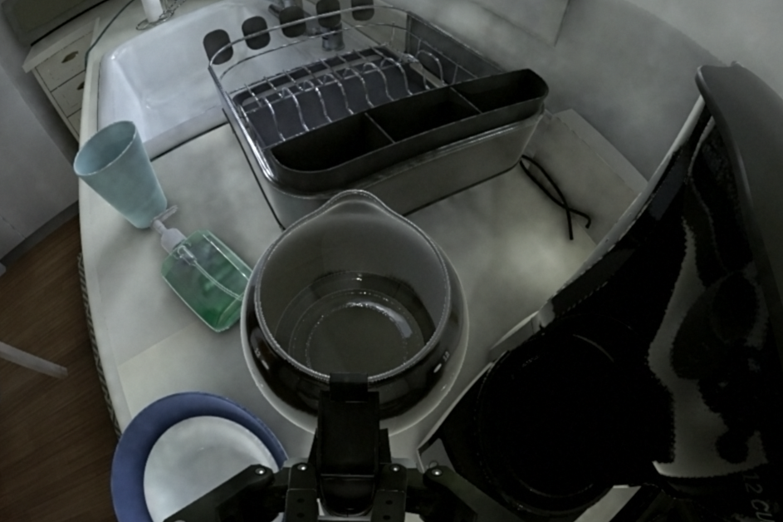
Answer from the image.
The dish rack at (502, 150) appears at a camera distance of 33.4 cm.
In the camera picture, the vertical way to aim at the cutlery caddy is up.
The gripper's remaining advance to be level with the cutlery caddy is 14.2 cm.
Along its own axes, the gripper should go toward the dish rack at (502, 150) by 14.6 cm right and 21.3 cm up.
